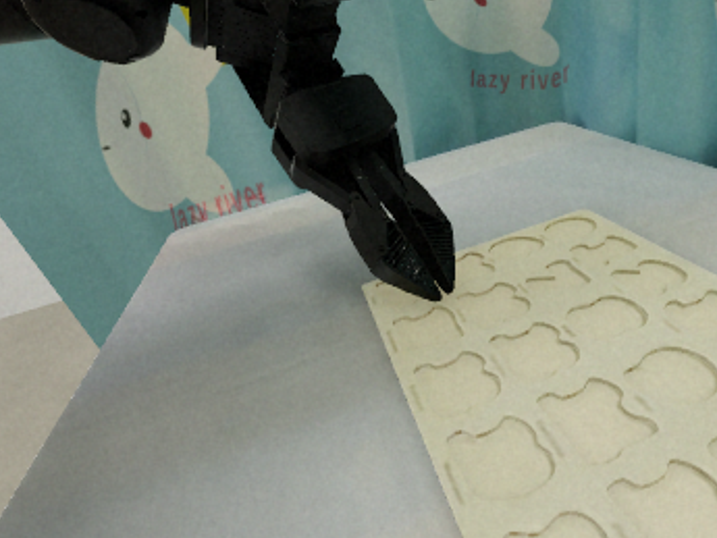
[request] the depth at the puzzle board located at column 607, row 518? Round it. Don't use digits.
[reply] seventeen centimetres
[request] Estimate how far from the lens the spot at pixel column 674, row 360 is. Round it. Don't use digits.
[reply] twenty-two centimetres
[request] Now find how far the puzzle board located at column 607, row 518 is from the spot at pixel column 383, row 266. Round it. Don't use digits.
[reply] twenty centimetres
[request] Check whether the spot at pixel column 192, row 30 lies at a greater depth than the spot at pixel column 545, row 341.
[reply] yes
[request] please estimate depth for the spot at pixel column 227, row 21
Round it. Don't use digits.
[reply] thirty-four centimetres
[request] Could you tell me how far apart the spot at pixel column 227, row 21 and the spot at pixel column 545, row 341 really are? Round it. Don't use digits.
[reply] thirty-one centimetres
